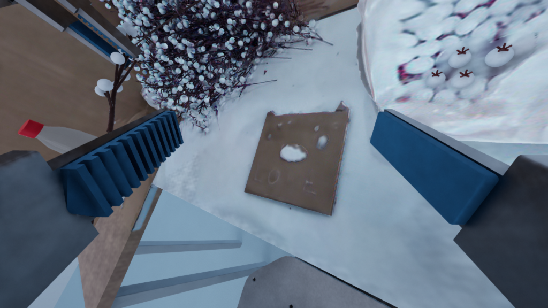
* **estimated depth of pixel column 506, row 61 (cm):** 14
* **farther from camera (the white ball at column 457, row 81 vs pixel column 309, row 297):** pixel column 309, row 297
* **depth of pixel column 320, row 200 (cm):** 23
